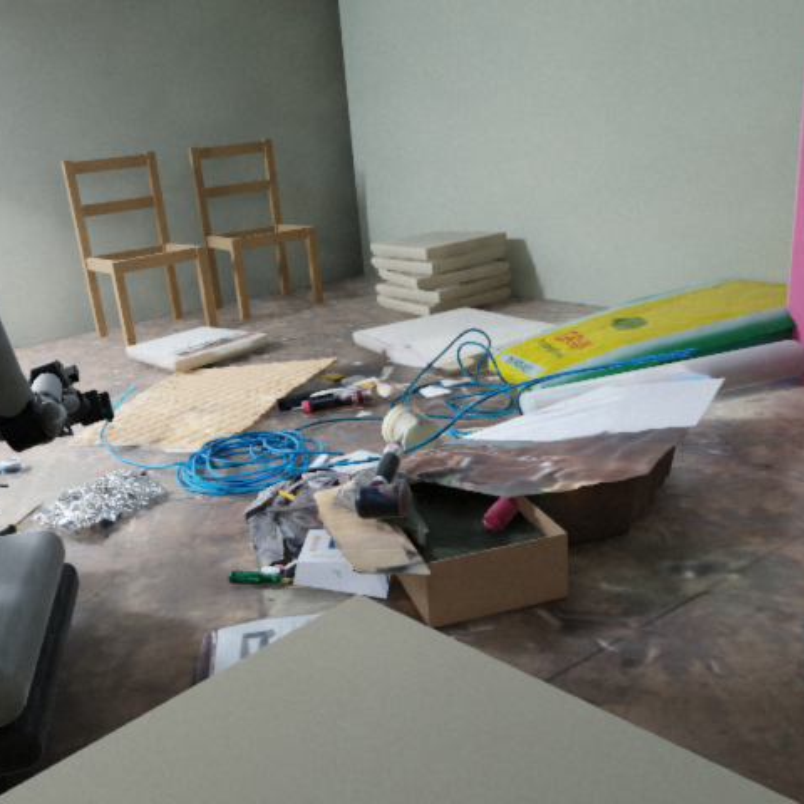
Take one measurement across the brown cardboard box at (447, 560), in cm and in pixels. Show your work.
Actual span ≈ 39.4 cm
Edge pixels: (343, 554), (567, 567)
Span in pixels = √((567 − 343)² + (567 − 554)²) = 224 px
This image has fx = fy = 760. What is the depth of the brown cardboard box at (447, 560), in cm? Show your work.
Depth = focal length × actual span / span in pixels = 760 × 39.4 / 224 = 133.7 cm
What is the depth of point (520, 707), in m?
0.465
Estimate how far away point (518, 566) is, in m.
1.302
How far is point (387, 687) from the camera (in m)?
0.496
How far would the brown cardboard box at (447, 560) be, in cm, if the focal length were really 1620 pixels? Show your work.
Depth = focal length × actual span / span in pixels = 1620 × 39.4 / 224 = 284.9 cm
